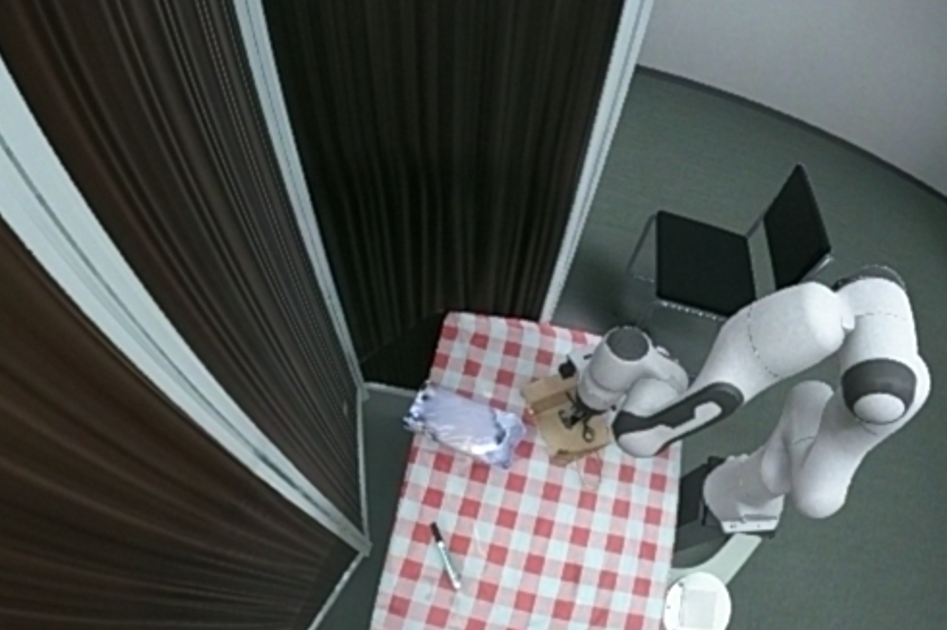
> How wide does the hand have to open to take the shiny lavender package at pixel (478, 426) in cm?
Best guess: 12 centimeters.
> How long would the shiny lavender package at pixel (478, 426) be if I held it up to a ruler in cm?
Approximately 24 centimeters.
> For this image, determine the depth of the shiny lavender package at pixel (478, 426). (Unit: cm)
Approximately 105 centimeters.
